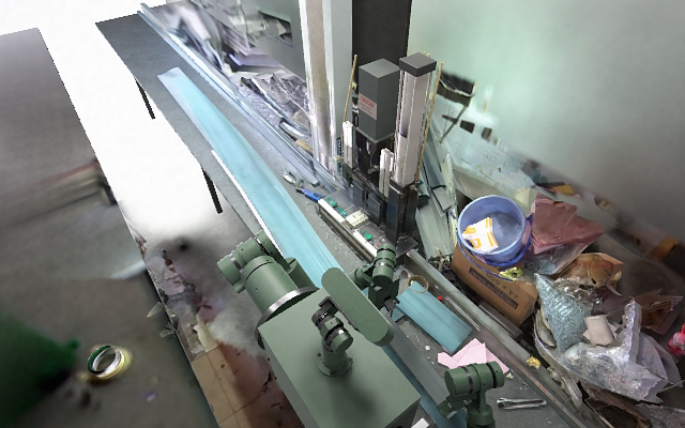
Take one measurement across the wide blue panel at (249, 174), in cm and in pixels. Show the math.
Actual span ≈ 18.4 cm
Opposite edges: (235, 185), (265, 163)
Apparent span = √((265 − 235)² + (185 − 163)²) = 37 px
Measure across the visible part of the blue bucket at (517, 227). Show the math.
Actual span ≈ 24.9 cm
Opposite edges: (477, 267), (508, 197)
Apparent span = √((508 − 477)² + (267 − 197)²) = 77 px
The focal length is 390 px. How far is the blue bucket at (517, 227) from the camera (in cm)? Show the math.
Depth = focal length × actual span / apparent span = 390 × 24.9 / 77 = 126.1 cm
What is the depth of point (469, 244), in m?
1.32
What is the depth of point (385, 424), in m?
0.67
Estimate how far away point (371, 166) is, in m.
1.53
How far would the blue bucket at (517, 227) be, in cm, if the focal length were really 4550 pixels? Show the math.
Depth = focal length × actual span / apparent span = 4550 × 24.9 / 77 = 1471.4 cm
